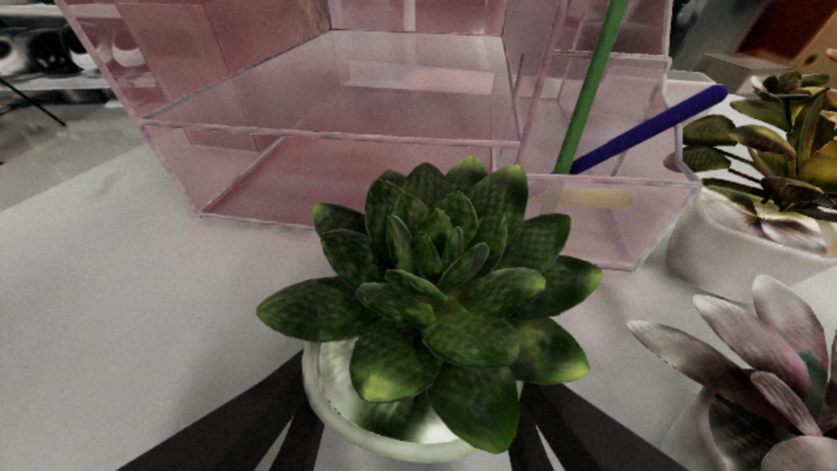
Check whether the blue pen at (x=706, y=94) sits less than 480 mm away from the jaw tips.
yes
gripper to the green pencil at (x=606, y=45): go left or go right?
The green pencil at (x=606, y=45)? right.
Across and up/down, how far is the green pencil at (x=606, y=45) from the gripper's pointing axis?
It's 110 mm to the right and 107 mm up in the gripper's frame.
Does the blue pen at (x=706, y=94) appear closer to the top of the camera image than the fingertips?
Yes.
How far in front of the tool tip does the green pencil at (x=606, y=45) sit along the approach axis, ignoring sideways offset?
About 127 mm, forward only.
